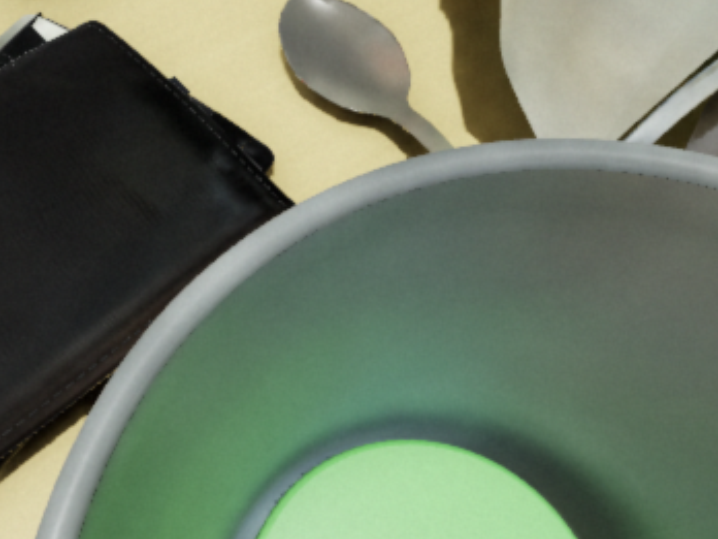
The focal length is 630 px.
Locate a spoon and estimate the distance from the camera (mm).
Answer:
(374,85), 184 mm

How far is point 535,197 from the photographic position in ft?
0.219

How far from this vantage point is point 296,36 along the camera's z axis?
0.189 metres

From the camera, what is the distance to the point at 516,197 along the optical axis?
6.6 centimetres

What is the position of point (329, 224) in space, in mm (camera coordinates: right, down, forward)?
(-4, -3, 57)

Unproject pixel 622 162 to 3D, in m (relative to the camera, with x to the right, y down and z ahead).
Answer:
(0.022, -0.008, 0.064)

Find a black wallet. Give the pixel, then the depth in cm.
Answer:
[27,240], 12.8 cm

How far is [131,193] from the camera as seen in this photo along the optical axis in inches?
5.44

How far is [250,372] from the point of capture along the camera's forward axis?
0.065 metres

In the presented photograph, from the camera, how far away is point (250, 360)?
0.209ft

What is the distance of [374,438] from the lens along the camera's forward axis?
0.124 meters

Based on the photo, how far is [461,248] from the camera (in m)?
0.071
